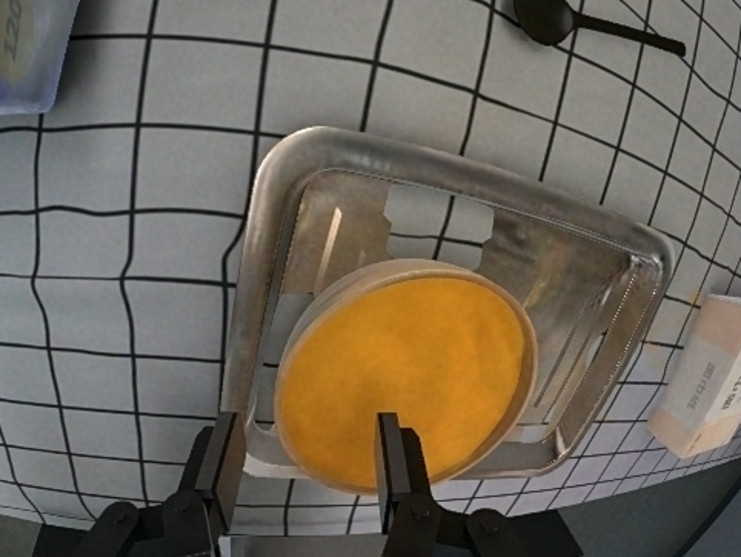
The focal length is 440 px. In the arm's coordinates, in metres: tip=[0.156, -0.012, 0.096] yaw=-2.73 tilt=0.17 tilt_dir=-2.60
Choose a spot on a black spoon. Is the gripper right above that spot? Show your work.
Black spoon: pixel (540, 16)
Going straight down, the gripper lands at: (300, 394)
Gap right in the image ≈ 0.118 m
Gap up in the image ≈ 0.160 m
Image right, in the arm's axes = (cos(yaw), sin(yaw)) = (cos(-2.73), sin(-2.73)) = (-0.916, -0.400)
Image up, in the arm's axes = (-sin(yaw), cos(yaw)) = (0.400, -0.916)
Move = gap right × image right + gap up × image up = 0.118 × (-0.916, -0.400) + 0.160 × (0.400, -0.916) = (-0.044, -0.194) m
Target = tip + move = (0.156, -0.012) + (-0.044, -0.194) = (0.112, -0.206) m
Distance to move = √((-0.044)² + (-0.194)²) = 0.199 m
Lined up (within 0.02 m)? 0.199 ≥ 0.02, so no
